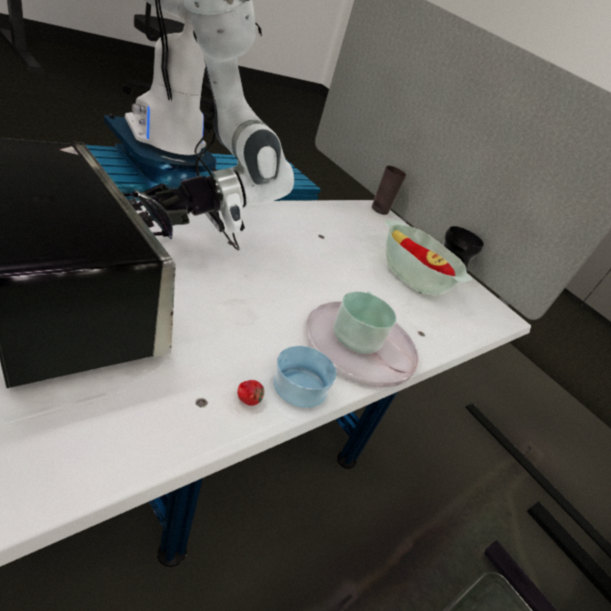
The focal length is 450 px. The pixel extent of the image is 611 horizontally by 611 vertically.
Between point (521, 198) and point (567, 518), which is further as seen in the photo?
point (567, 518)

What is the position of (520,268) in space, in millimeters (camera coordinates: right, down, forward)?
(681, -111, 1373)

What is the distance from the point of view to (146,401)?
74.2 cm

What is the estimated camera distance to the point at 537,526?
142.5 centimetres

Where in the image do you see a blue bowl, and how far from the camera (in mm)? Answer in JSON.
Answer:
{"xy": [310, 368], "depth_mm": 890}

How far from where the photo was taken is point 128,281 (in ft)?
2.237

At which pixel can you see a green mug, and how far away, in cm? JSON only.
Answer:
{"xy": [347, 317], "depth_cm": 94.5}

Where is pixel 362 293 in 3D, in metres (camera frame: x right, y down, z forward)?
(0.135, -0.022, 1.026)

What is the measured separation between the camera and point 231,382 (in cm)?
82.3

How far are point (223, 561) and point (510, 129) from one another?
1.451 m

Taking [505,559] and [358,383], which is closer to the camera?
[358,383]

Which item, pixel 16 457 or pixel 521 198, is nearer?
pixel 16 457

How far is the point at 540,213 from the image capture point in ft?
4.288

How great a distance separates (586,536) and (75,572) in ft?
5.350

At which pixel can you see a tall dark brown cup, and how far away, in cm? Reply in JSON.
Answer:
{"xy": [385, 192], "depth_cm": 162.4}

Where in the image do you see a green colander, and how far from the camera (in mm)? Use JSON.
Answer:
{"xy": [415, 278], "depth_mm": 1247}

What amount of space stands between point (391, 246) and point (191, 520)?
0.872 metres

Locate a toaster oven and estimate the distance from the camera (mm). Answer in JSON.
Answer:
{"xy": [46, 264], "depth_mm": 623}

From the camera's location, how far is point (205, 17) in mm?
834

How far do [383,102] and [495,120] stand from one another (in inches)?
18.24

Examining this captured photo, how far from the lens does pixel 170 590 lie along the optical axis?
1.020 meters

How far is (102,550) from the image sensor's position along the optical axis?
41.83 inches
